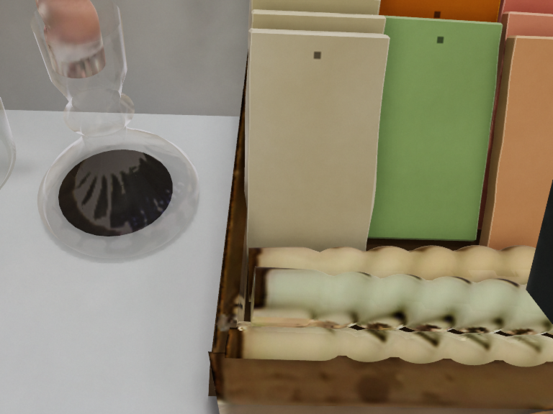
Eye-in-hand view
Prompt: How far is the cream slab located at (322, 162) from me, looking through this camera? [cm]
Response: Approx. 21.6 centimetres.

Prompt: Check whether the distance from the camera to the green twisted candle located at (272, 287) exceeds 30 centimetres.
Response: Nope.

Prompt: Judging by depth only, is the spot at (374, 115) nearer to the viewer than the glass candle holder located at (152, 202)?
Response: Yep.

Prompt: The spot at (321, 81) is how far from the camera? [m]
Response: Approx. 0.205 metres.

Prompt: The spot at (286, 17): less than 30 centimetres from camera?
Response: Yep.

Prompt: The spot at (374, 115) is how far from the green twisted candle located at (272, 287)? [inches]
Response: Approx. 3.0 inches.

